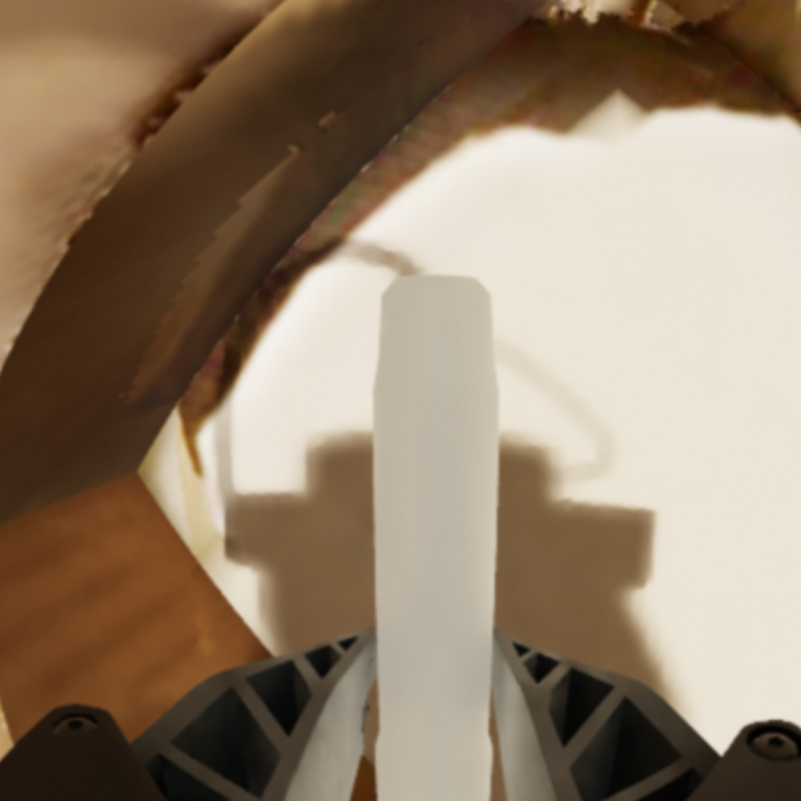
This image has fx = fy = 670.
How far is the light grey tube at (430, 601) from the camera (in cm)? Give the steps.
Physical size ≈ 1.8 cm
Edges: (375, 601), (494, 601)
Apparent size = 494 - 375 = 119 px
Depth = focal length · physical size / apparent size = 670 · 1.8 / 119 = 10.1 cm
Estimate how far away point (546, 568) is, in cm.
22.9
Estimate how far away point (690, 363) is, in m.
0.211
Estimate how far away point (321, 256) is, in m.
0.224
